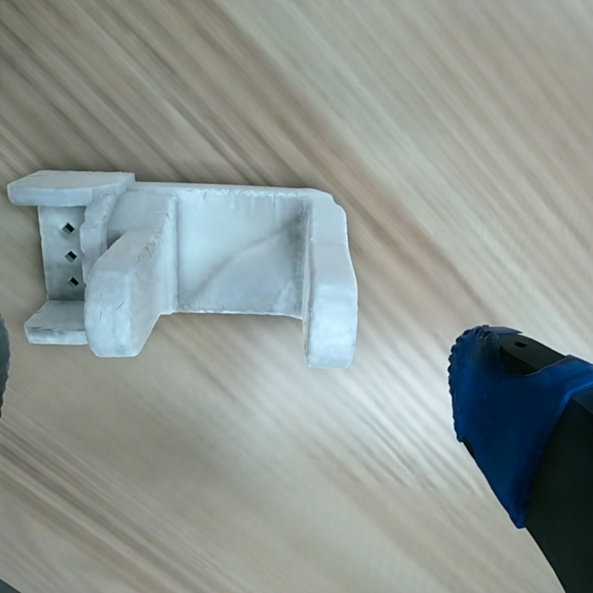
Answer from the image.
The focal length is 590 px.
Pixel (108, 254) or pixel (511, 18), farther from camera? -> pixel (511, 18)
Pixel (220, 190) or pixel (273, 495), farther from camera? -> pixel (273, 495)
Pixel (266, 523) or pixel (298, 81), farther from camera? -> pixel (266, 523)
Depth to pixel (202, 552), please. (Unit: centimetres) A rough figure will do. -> 22 centimetres
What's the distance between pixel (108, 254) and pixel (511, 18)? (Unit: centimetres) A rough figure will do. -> 12 centimetres
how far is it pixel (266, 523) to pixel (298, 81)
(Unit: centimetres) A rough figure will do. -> 15 centimetres
